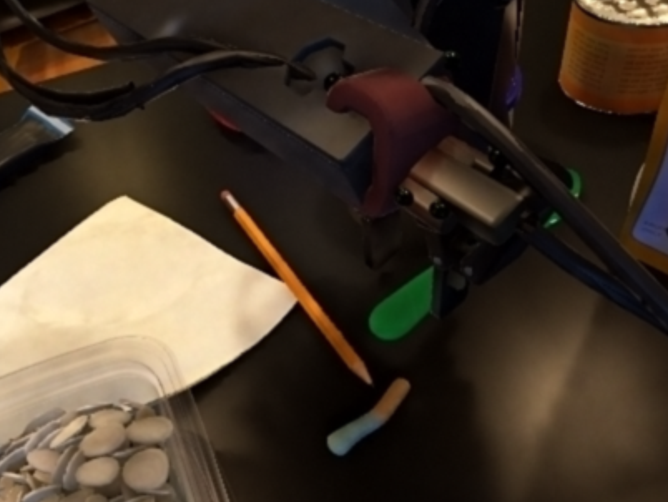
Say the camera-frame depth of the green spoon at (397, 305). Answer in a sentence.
It's 353 mm away.
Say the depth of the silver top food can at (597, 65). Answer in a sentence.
It's 438 mm away.
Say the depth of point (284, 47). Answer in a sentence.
It's 174 mm away.
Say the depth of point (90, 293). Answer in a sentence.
It's 392 mm away.
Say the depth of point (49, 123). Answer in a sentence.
It's 506 mm away.
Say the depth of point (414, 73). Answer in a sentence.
It's 153 mm away.
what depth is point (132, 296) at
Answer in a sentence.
The depth is 386 mm.
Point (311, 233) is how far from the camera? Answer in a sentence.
That's 409 mm.
